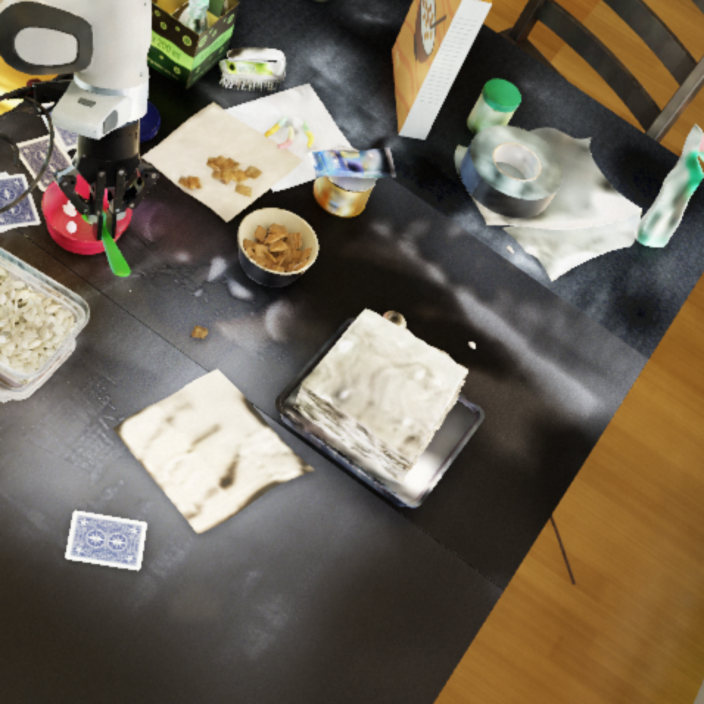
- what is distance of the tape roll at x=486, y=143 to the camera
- 203 cm.
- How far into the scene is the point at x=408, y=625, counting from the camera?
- 160 cm.
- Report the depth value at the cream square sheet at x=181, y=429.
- 165 cm.
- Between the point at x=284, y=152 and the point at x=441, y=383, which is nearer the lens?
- The point at x=441, y=383.
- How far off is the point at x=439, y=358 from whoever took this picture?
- 172 cm.
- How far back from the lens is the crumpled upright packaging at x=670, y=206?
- 202 cm.
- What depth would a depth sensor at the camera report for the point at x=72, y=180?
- 160 cm.
